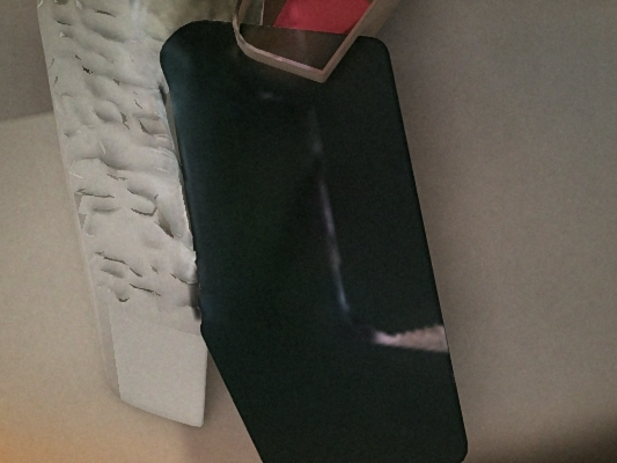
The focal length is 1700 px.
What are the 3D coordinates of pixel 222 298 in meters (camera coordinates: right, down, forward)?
(-0.081, 0.063, 1.606)

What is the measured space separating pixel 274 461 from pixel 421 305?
0.202 m

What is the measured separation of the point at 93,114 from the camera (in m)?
1.610

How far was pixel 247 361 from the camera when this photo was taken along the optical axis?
5.257 ft

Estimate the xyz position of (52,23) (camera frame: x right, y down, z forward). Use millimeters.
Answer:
(-244, -198, 1617)

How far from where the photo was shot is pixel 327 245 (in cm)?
160.8

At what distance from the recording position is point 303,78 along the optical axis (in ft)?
5.305

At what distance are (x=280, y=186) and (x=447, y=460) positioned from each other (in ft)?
0.992

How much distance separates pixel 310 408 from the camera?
1600 millimetres

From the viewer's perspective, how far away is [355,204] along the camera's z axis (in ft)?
5.284

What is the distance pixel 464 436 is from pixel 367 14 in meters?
0.407

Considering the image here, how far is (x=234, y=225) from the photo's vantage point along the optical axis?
5.280 ft

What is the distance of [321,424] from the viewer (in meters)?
1.599

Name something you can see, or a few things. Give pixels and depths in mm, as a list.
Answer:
- black case [309, 258]: 1608 mm

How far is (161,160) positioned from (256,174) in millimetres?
92
